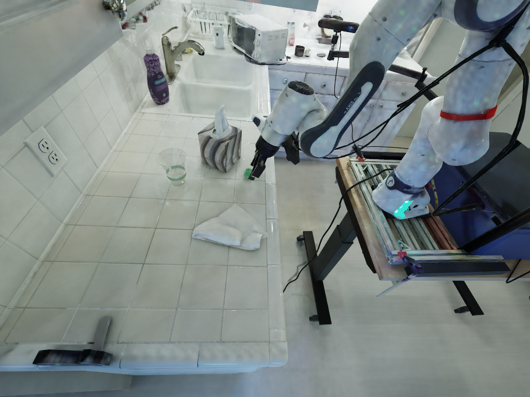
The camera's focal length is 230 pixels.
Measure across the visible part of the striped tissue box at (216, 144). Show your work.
Real size ≈ 17.4 cm
Edge pixels: (198, 137), (240, 154)
Apparent size = √((240 − 198)² + (154 − 137)²) = 45 px
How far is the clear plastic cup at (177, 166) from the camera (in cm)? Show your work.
Real size ≈ 12.1 cm
Edge pixels: (166, 149), (186, 180)
Apparent size = √((186 − 166)² + (180 − 149)²) = 37 px
Depth = focal length × real size ÷ apparent size = 230 × 12.1 ÷ 37 = 75.2 cm
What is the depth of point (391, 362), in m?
1.304
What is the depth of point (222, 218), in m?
0.708
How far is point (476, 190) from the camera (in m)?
0.778
